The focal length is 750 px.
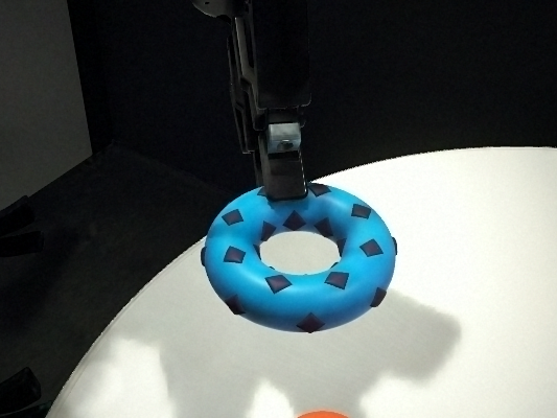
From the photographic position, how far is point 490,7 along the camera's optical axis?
5.404ft

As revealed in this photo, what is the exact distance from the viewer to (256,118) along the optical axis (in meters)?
0.389

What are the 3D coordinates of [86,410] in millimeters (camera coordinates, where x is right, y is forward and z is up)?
(-140, 549, -147)

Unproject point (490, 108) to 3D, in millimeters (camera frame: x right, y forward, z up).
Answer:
(503, 1777, 239)

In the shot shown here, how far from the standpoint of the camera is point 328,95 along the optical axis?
80.16 inches

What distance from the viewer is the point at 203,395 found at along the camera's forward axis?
0.561m

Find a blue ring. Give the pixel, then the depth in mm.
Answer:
(254, 303), 345 mm

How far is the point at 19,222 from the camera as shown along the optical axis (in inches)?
30.62

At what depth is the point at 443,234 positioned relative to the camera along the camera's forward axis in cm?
71.0

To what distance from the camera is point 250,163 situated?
7.739ft

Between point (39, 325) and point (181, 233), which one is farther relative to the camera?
point (181, 233)

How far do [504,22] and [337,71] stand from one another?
1.566 ft

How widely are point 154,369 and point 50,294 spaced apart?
164.1cm

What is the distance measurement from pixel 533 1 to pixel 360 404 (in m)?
1.277

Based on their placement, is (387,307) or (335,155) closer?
(387,307)

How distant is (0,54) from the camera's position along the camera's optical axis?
2155 millimetres

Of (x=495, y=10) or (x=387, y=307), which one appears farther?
(x=495, y=10)

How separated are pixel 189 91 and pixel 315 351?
1835 millimetres
